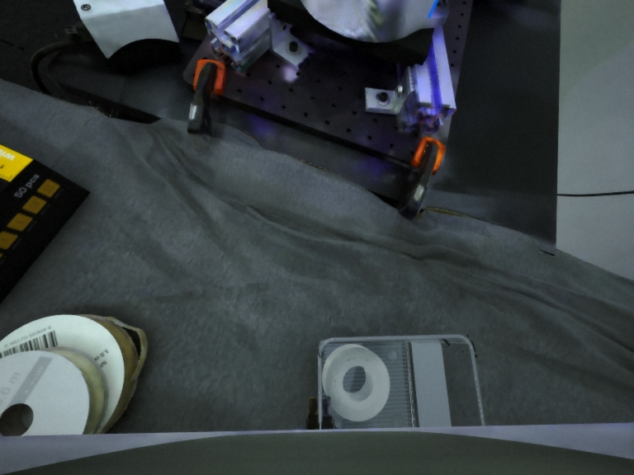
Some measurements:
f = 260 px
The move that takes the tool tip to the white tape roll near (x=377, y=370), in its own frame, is 4.6cm right, 1.2cm up and 3.2cm forward.
